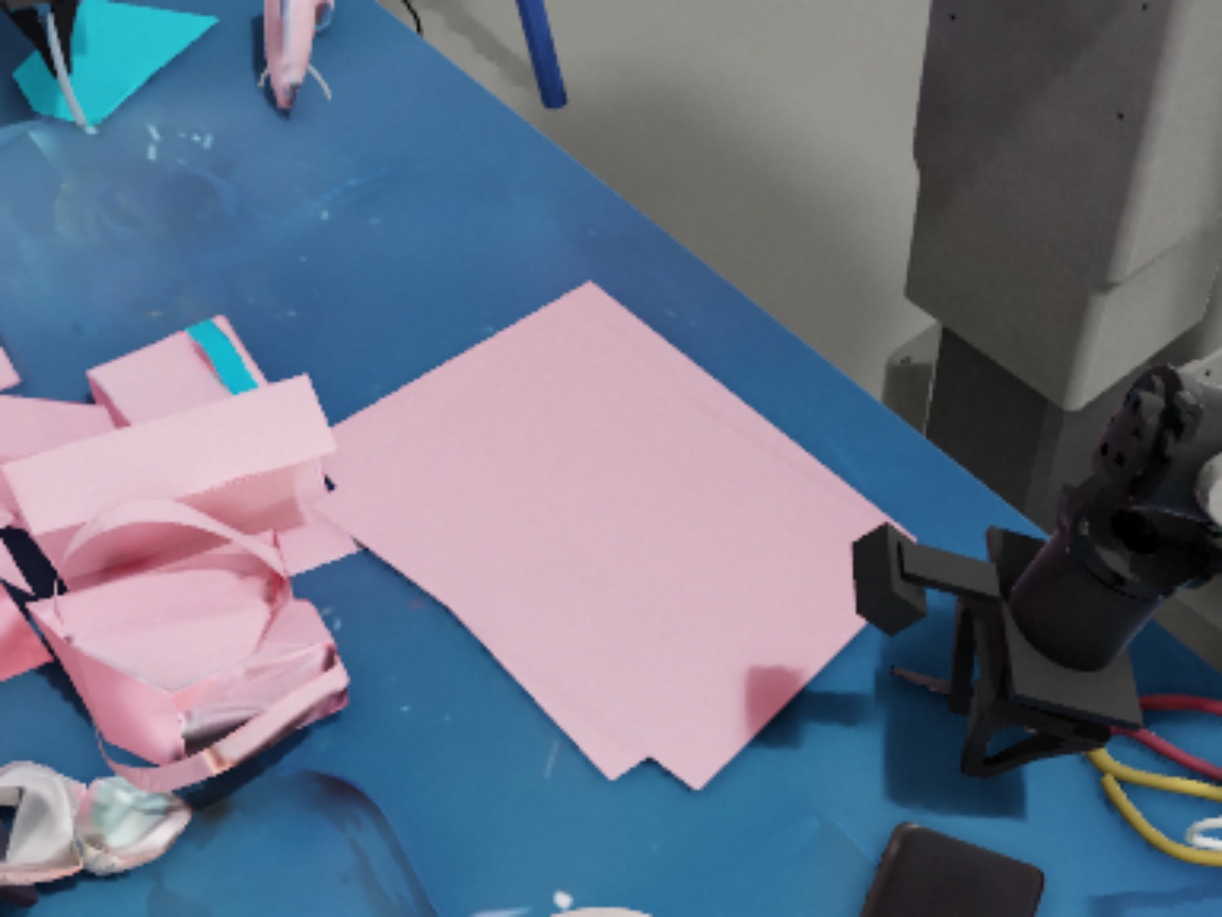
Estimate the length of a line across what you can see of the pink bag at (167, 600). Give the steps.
Physical size ≈ 14.0 cm
Endpoints: (117, 503), (249, 757)
Size in the image = √((249 − 117)² + (757 − 503)²) = 286 px
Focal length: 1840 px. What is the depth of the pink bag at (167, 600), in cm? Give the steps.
Distance = focal length × physical size ÷ size in the image = 1840 × 14.0 ÷ 286 = 90.1 cm
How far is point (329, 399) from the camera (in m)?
1.13
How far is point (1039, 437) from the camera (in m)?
1.34
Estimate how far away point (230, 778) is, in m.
0.95
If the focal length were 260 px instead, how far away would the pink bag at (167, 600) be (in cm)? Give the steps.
Distance = focal length × physical size ÷ size in the image = 260 × 14.0 ÷ 286 = 12.7 cm
